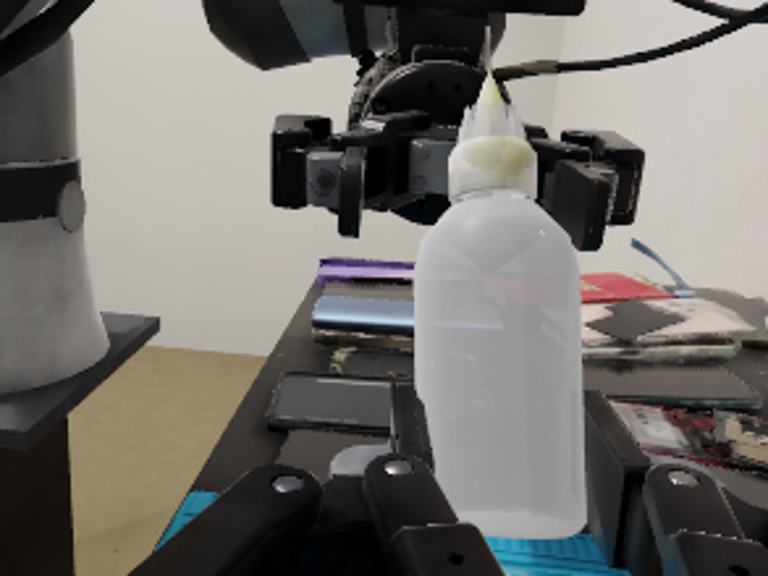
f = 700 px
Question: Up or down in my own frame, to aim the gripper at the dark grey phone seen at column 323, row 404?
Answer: Move down.

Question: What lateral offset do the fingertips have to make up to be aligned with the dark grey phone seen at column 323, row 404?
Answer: Looks like 6 centimeters to the left.

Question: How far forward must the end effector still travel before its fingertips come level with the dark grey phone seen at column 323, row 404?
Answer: 28 centimeters more.

